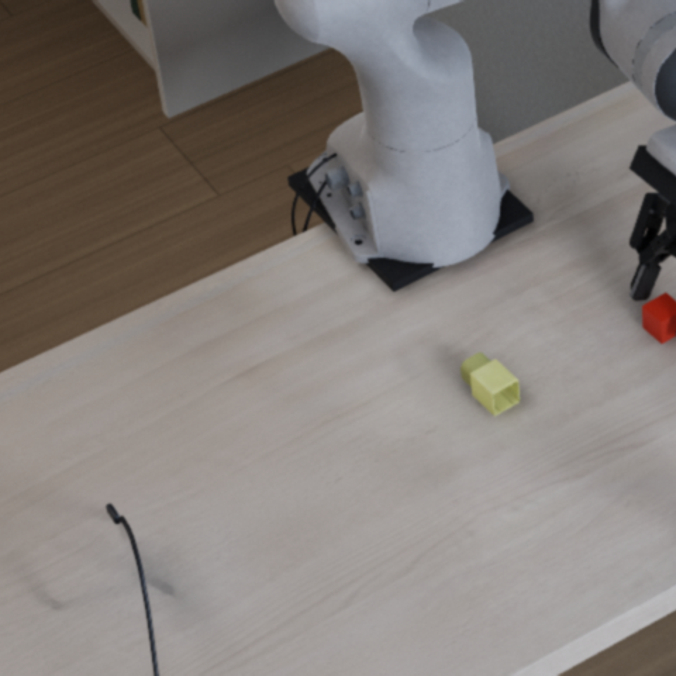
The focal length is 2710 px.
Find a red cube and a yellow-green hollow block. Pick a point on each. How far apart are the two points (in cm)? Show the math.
Red cube: pixel (662, 323), depth ≈ 261.2 cm
Yellow-green hollow block: pixel (502, 382), depth ≈ 256.3 cm
Difference across the image ≈ 16.4 cm
Depth difference = 261.2 − 256.3 = 4.9 cm
Straight-line distance = √(difference across the image² + depth difference²) = √(16.4² + 4.9²) = 17.1 cm
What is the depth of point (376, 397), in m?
2.600
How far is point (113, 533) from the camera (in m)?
2.495
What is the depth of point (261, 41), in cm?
406.9
